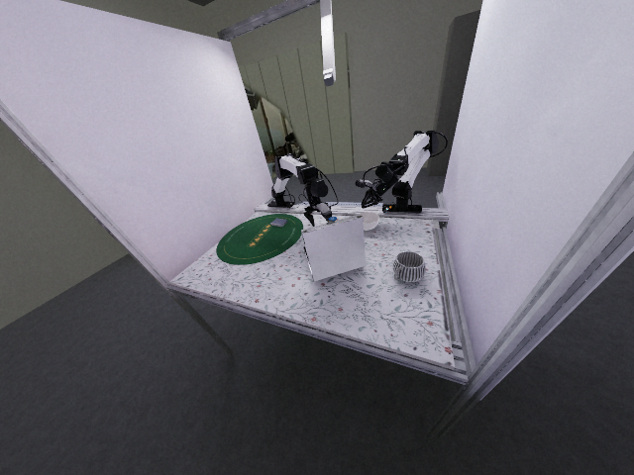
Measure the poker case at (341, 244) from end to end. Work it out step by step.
Actual span ~ 21.5 cm
Opposite edges: (305, 256), (364, 238)
Apparent span = sqrt((364 - 305)**2 + (256 - 238)**2) = 62 px
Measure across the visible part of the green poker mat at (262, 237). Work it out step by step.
Actual span ~ 48.6 cm
Opposite edges: (216, 253), (302, 225)
Apparent span = sqrt((302 - 216)**2 + (253 - 225)**2) = 90 px
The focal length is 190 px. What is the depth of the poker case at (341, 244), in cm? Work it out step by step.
Depth = focal length * actual span / apparent span = 190 * 21.5 / 62 = 65.9 cm
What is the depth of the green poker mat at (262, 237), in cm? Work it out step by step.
Depth = focal length * actual span / apparent span = 190 * 48.6 / 90 = 102.6 cm
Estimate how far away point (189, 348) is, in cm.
142.6
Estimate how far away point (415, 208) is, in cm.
103.9
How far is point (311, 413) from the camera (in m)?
1.015
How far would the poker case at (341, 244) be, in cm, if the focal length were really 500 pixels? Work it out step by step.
Depth = focal length * actual span / apparent span = 500 * 21.5 / 62 = 173.4 cm
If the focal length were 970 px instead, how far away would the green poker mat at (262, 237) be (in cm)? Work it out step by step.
Depth = focal length * actual span / apparent span = 970 * 48.6 / 90 = 523.8 cm
